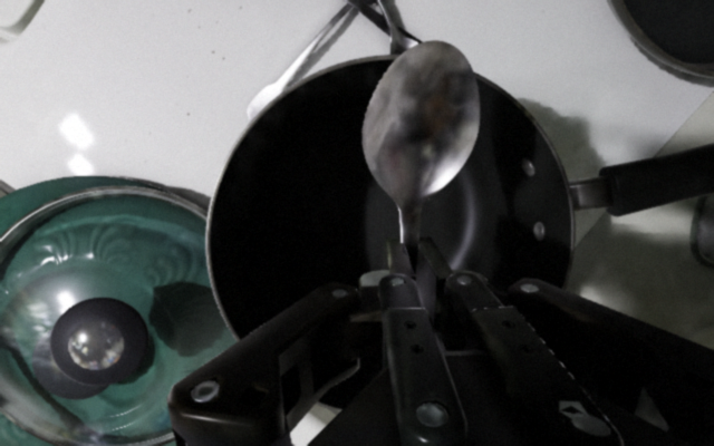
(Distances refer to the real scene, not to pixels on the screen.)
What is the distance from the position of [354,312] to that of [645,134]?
1.057 ft

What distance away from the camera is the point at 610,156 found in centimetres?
32.3

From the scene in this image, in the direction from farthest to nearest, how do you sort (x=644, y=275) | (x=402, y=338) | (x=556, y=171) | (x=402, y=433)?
(x=644, y=275) > (x=556, y=171) > (x=402, y=338) > (x=402, y=433)

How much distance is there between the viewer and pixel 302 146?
30.2cm

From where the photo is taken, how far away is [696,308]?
26.1cm

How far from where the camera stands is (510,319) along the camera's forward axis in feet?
0.323

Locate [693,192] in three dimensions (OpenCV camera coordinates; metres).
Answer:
(0.166, -0.015, 0.200)

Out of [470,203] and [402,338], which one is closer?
[402,338]

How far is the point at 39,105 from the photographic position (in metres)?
0.289

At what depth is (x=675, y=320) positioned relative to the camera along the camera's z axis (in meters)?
0.266

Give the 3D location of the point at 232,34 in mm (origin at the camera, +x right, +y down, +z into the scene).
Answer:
(-89, -135, 290)

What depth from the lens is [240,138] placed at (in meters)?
0.187

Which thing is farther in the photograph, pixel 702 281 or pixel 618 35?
pixel 618 35

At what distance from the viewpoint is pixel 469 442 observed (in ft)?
0.242

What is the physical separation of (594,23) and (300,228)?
0.270m

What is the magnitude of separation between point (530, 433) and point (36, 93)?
36.1 cm

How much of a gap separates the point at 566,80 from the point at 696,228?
139mm
